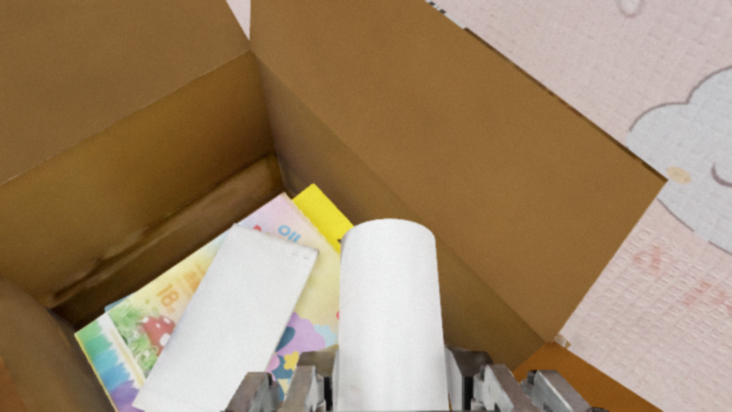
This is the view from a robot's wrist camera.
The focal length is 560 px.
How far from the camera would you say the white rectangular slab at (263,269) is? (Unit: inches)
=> 14.8
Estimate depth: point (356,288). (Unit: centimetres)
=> 21.9
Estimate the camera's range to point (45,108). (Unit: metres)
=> 0.355
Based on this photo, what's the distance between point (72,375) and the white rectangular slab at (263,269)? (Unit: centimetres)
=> 16.7
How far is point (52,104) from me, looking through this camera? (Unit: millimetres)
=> 357
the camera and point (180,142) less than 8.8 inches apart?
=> No.
